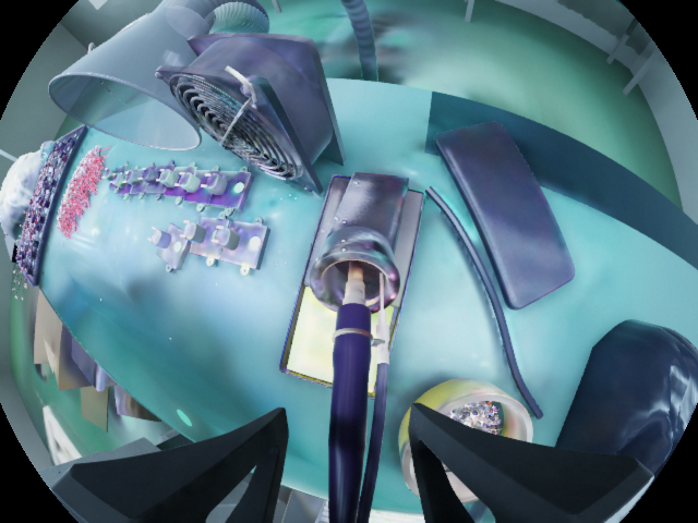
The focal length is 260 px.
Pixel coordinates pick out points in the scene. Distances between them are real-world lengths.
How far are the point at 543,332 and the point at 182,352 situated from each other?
0.310 metres

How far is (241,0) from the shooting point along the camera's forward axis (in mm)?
176

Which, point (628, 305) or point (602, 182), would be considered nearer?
point (628, 305)

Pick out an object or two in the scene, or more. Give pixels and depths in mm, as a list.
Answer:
- purple module (233, 193): 205 mm
- fume extractor fan (235, 86): 94 mm
- phone (504, 196): 174 mm
- soldering iron (346, 459): 73 mm

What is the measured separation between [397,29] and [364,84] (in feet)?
5.357

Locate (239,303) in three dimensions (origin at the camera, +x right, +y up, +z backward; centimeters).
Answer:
(-8.8, -3.4, -19.5)

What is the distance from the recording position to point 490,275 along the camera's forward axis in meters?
0.175

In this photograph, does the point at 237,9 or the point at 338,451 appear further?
the point at 237,9

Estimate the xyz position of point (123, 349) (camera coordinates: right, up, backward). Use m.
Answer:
(-0.256, -0.100, -0.204)

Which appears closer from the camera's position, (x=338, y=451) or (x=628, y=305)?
(x=338, y=451)

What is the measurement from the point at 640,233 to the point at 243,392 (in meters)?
0.435

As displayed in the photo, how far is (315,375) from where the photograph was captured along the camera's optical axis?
0.541 ft

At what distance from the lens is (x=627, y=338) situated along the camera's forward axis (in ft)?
0.392

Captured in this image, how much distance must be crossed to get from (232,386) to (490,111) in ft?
1.130

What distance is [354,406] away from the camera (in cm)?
8.6

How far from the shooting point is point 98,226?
0.801 ft

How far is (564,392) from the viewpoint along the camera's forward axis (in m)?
0.146

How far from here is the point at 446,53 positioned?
42.66 inches
